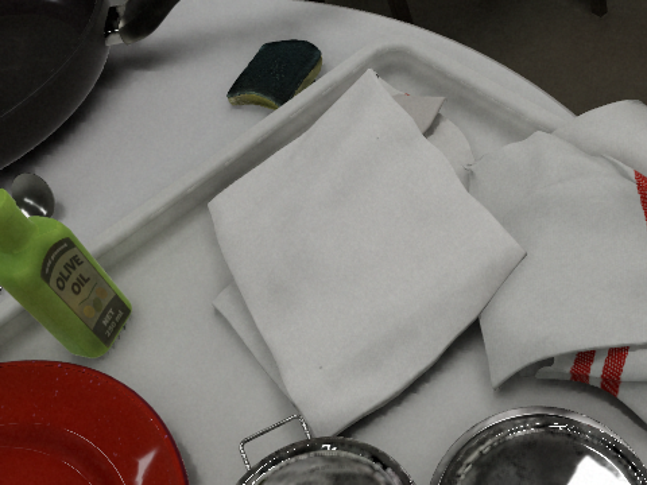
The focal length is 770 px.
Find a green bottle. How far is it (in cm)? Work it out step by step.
Location: (61, 299)
Opposite edges: (20, 304), (80, 242)
Size in the image = sqrt((80 - 20)**2 + (304 - 242)**2) = 86 px
Physical size ~ 4.4 cm
Depth = focal length * physical size / size in the image = 770 * 4.4 / 86 = 39.4 cm
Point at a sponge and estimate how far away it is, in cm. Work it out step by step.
Location: (294, 61)
Opposite edges: (256, 104), (305, 40)
Size in the image = sqrt((305 - 256)**2 + (104 - 40)**2) = 81 px
Physical size ~ 6.5 cm
Depth = focal length * physical size / size in the image = 770 * 6.5 / 81 = 61.8 cm
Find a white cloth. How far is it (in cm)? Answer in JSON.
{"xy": [351, 297], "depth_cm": 41.6}
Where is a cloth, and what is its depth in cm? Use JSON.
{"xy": [585, 217], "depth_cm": 40.3}
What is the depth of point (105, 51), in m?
0.612
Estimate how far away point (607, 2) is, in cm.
178.6
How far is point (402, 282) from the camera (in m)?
0.410
